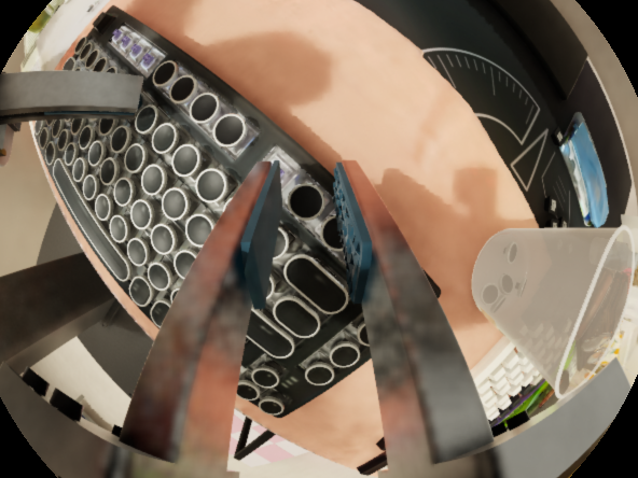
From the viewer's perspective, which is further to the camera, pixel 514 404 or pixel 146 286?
pixel 514 404

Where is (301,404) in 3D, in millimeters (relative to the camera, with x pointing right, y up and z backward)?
(-11, -109, -134)

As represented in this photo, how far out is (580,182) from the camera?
0.439 ft

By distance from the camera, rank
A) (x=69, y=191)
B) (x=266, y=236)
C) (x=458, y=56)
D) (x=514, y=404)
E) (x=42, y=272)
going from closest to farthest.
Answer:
(x=266, y=236)
(x=69, y=191)
(x=458, y=56)
(x=514, y=404)
(x=42, y=272)

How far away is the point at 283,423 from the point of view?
0.540 ft

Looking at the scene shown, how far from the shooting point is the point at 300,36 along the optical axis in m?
0.121

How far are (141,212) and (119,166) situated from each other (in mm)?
35

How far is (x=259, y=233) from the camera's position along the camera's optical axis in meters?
0.052

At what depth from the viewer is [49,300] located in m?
0.231

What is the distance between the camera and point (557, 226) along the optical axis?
141mm

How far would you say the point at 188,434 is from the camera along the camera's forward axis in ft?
0.060

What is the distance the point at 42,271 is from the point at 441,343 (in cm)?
59.0

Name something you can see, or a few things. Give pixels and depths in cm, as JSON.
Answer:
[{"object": "round black keycap", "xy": [300, 200], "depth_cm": 10.3}, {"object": "translucent plastic cup", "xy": [560, 300], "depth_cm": 6.4}, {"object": "plastic package", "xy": [576, 170], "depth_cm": 13.2}]

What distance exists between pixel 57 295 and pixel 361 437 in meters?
0.543

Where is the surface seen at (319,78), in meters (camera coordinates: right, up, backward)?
(0.001, 0.099, -0.126)

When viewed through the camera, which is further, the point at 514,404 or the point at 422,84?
the point at 514,404

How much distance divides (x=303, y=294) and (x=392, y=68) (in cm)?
14.9

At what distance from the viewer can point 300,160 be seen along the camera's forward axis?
0.107 meters
